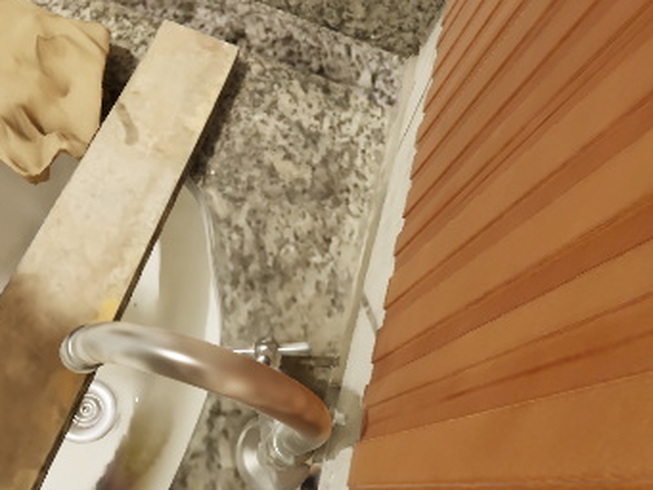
### Would the spot at (x=106, y=347) be more than 22 cm from the camera in this shot? Yes or no?
No.

### Depth to the tap spout at (x=295, y=406), please.
Around 16.2 cm.

### Depth estimate for the metal tap at (x=259, y=458), please.
Around 28.4 cm.

### how far the spot at (x=66, y=157) from the spot at (x=316, y=238)
Around 24.2 cm.

### Depth to the spot at (x=316, y=238), please.
Around 38.9 cm.

